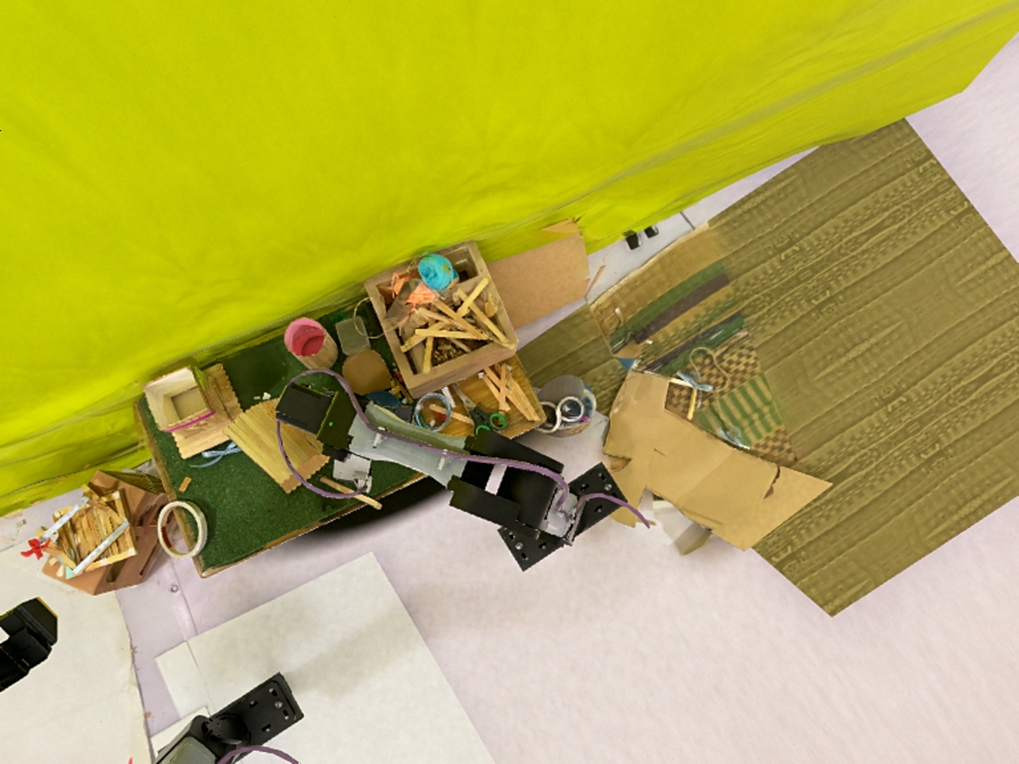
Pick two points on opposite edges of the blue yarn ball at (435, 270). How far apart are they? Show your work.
Actual size ≈ 6.2 cm
Edge pixels: (423, 258), (451, 285)
Apparent size = √((451 - 423)² + (285 - 258)²) = 39 px
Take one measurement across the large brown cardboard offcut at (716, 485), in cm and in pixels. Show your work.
Actual size ≈ 40.0 cm
Edge pixels: (607, 416), (779, 525)
Apparent size = √((779 - 607)² + (525 - 416)²) = 204 px
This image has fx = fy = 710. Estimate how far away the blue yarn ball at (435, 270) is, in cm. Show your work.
Distance from the camera = focal length × actual size / apparent size = 710 × 6.2 / 39 = 112.9 cm
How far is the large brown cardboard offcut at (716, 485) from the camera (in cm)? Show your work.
Distance from the camera = focal length × actual size / apparent size = 710 × 40.0 / 204 = 139.2 cm
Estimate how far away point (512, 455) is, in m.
0.77
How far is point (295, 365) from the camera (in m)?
1.21
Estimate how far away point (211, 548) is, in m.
1.15
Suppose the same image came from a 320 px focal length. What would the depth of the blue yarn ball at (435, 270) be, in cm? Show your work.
Distance from the camera = focal length × actual size / apparent size = 320 × 6.2 / 39 = 50.9 cm
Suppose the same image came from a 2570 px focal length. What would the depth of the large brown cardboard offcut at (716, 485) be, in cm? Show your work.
Distance from the camera = focal length × actual size / apparent size = 2570 × 40.0 / 204 = 503.9 cm
